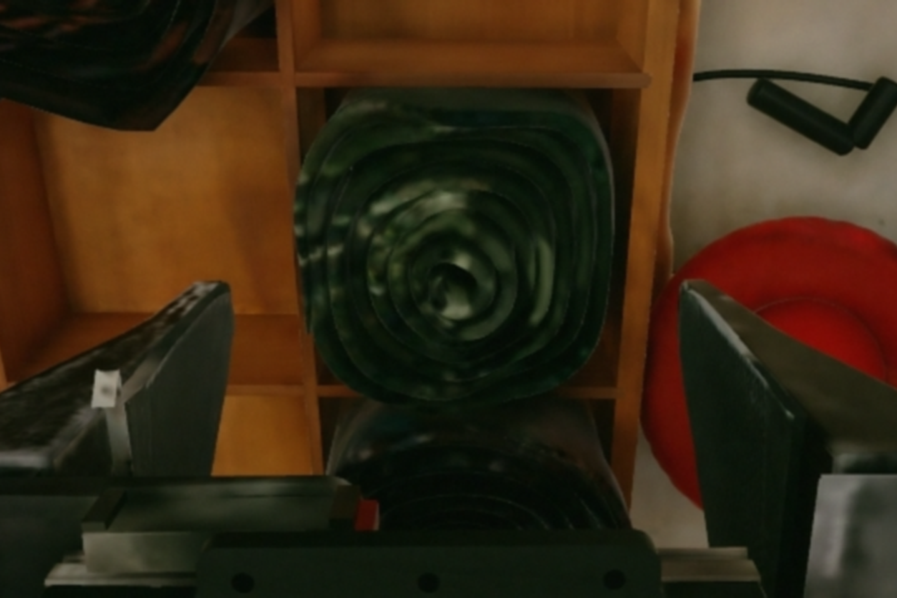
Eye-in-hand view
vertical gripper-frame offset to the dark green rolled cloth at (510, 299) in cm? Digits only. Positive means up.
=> 0.1
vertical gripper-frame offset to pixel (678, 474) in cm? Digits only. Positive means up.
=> -5.9
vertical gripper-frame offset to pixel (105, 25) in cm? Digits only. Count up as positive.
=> 6.3
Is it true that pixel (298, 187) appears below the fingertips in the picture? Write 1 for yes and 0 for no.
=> 0
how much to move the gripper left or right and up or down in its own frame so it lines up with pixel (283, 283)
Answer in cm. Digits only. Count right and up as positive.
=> (-5.4, -1.7)
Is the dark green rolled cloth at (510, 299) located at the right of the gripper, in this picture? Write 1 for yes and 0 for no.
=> 1
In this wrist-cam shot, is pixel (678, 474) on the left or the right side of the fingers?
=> right
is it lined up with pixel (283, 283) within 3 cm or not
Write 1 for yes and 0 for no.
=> 0
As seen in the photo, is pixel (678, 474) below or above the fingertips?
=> below
